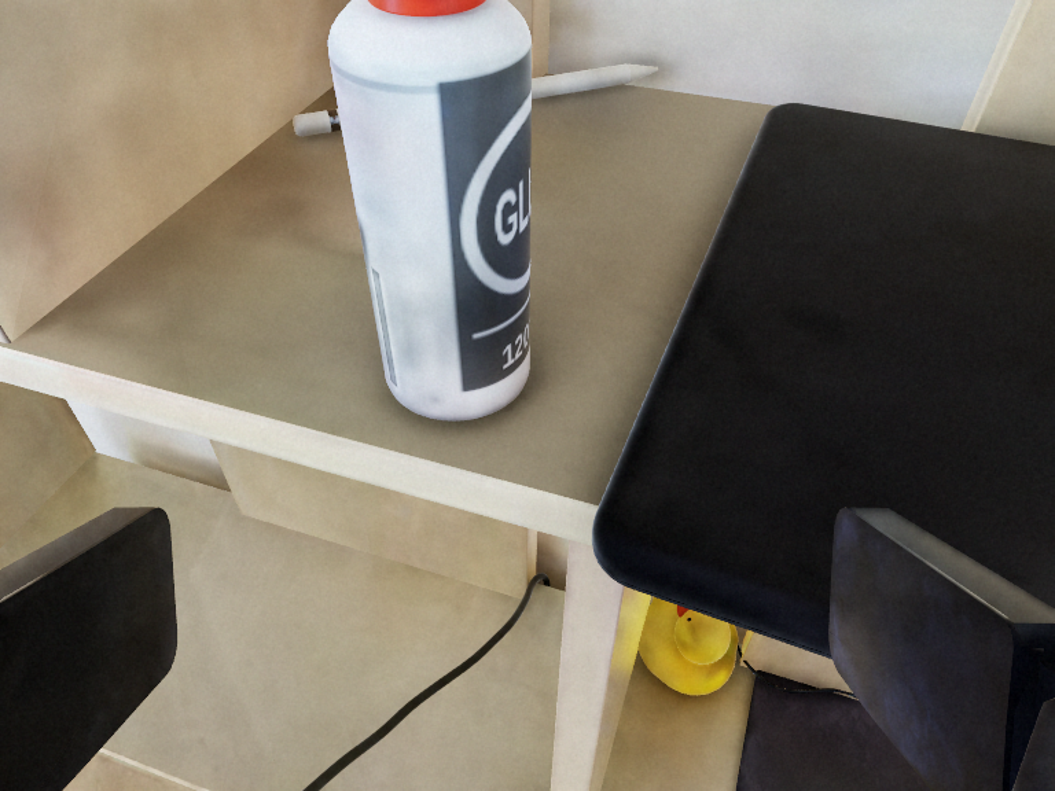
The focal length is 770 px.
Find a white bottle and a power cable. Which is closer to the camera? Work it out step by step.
White bottle: at (408, 175), depth ~ 15.8 cm
Power cable: at (455, 672), depth ~ 53.4 cm
Comparison: 15.8 < 53.4
Closer to the camera: white bottle
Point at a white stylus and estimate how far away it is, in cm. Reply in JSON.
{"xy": [572, 78], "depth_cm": 35.8}
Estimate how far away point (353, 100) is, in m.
0.153
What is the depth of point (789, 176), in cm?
28.4
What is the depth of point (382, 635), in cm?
67.4
